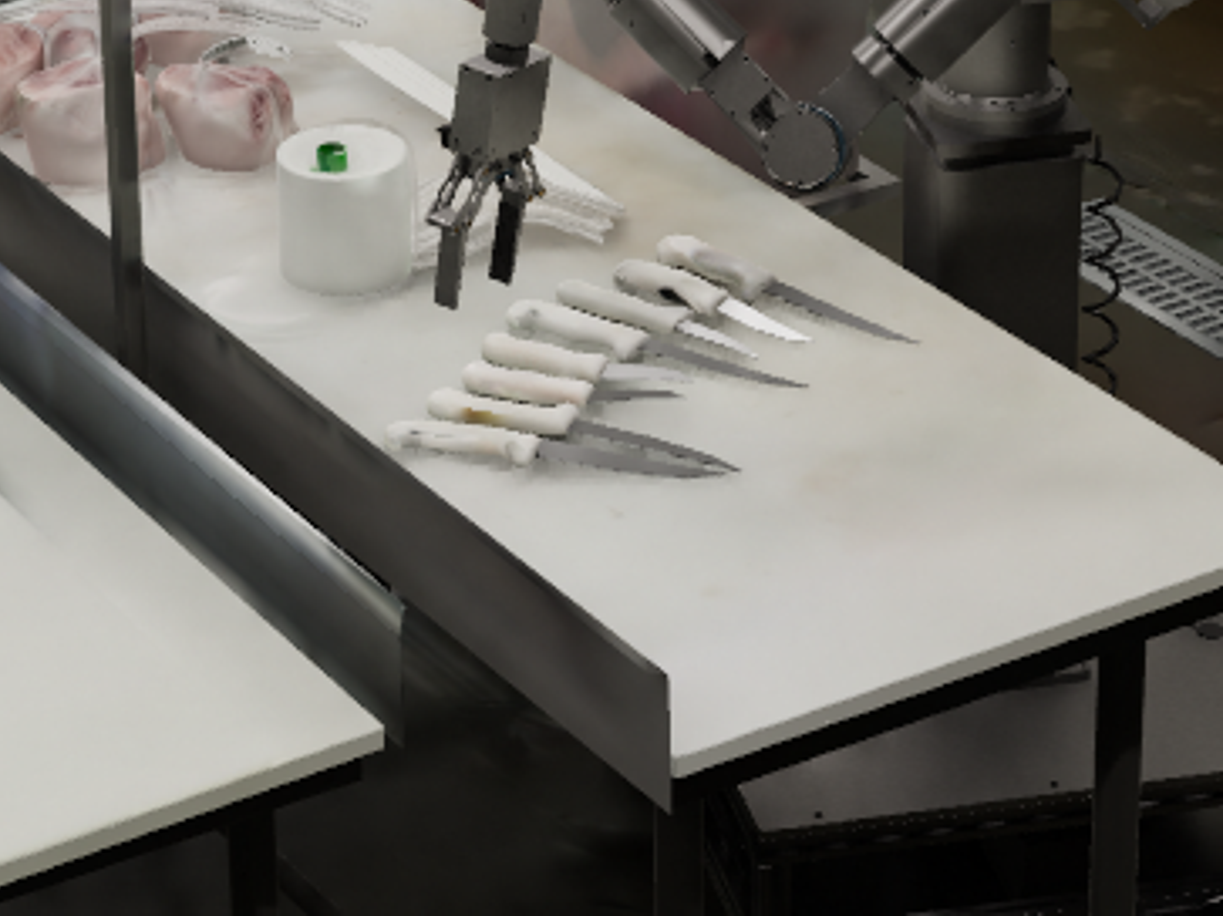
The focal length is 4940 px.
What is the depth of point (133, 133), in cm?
435.6
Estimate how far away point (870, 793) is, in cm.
467.5
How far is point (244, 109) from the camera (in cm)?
478.9
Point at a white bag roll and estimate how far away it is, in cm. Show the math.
Pixel: (348, 186)
Edge pixels: (277, 207), (417, 207)
Apparent span = 417 - 277 = 140 px
Actual span ≈ 13.1 cm
Depth = focal length × actual span / apparent span = 4940 × 13.1 / 140 = 462.2 cm
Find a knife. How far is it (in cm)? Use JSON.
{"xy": [534, 385], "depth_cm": 434.6}
